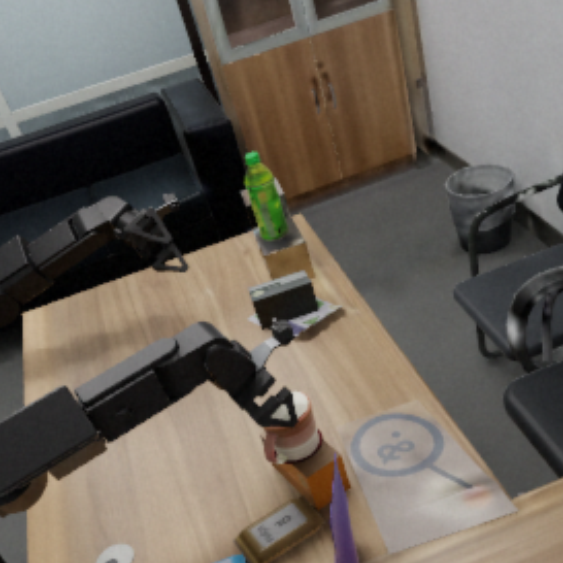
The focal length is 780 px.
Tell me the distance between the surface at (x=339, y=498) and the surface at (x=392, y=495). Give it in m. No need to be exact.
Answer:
0.2 m
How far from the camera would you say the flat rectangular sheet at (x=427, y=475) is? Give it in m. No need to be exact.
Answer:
1.2 m
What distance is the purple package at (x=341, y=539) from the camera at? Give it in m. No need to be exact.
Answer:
1.0 m
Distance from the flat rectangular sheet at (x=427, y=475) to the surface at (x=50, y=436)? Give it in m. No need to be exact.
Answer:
0.6 m
